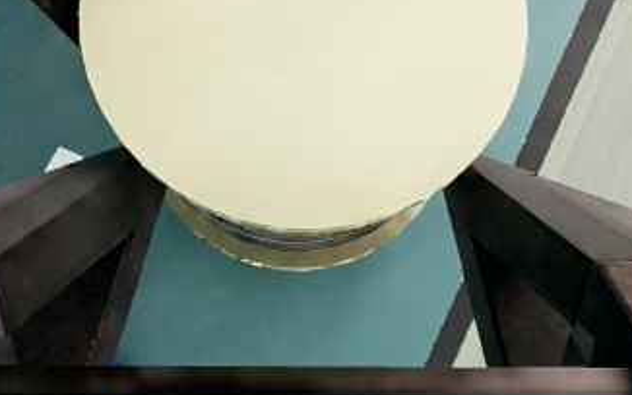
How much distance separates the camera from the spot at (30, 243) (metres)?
0.101 m
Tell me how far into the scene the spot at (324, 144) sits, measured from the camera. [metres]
0.129 m
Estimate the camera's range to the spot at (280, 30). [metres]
0.133 m
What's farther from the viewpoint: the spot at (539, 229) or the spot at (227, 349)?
the spot at (227, 349)
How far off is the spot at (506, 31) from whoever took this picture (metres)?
0.135 m
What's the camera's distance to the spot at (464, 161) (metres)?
0.130 m
